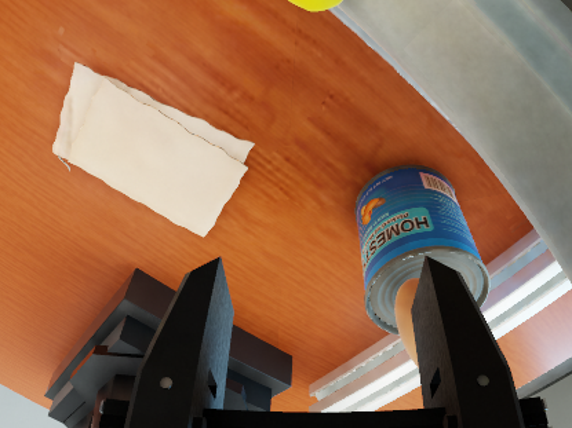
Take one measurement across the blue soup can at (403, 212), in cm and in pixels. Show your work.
Actual span ≈ 6.0 cm
Opposite edges: (358, 226), (455, 197)
Apparent span = √((455 − 358)² + (226 − 197)²) = 101 px
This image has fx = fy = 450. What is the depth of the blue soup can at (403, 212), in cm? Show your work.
Distance = focal length × actual span ÷ apparent span = 450 × 6.0 ÷ 101 = 26.7 cm
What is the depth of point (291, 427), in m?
0.087
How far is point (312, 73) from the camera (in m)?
0.233
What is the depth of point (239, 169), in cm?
26.5
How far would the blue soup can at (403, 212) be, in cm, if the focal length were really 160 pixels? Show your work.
Distance = focal length × actual span ÷ apparent span = 160 × 6.0 ÷ 101 = 9.5 cm
